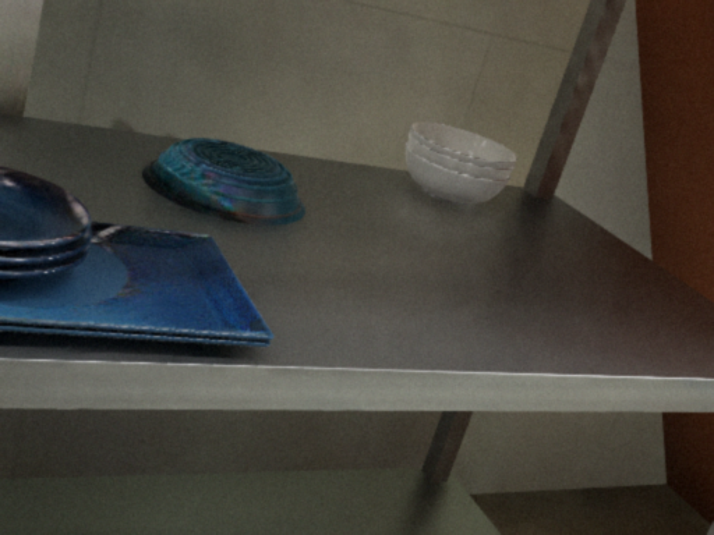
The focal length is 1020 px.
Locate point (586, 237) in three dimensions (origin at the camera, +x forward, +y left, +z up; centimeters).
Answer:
(142.0, -32.1, 4.2)

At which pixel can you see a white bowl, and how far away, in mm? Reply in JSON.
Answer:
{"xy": [439, 137], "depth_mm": 1450}

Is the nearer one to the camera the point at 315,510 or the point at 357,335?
the point at 357,335

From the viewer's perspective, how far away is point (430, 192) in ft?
4.568

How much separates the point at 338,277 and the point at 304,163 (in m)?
0.376

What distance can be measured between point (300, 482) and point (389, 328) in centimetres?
74.7

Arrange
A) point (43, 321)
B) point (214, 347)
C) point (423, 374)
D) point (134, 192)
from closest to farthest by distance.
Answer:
point (43, 321), point (214, 347), point (423, 374), point (134, 192)

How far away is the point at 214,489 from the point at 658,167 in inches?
37.24

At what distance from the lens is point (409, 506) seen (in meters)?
1.649

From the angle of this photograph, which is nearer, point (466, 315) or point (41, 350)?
point (41, 350)

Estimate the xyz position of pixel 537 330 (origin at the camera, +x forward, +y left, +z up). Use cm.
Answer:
(104.4, -18.5, -6.5)

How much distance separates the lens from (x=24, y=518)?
4.475 feet

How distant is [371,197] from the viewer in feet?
4.297

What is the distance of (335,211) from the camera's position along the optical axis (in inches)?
47.88

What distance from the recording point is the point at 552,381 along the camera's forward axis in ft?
3.139

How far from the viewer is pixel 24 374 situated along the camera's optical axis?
72.2cm

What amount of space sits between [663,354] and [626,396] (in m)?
0.098

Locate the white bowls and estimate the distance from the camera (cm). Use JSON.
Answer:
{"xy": [448, 172], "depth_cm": 132.9}

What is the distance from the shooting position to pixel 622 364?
102.5 cm
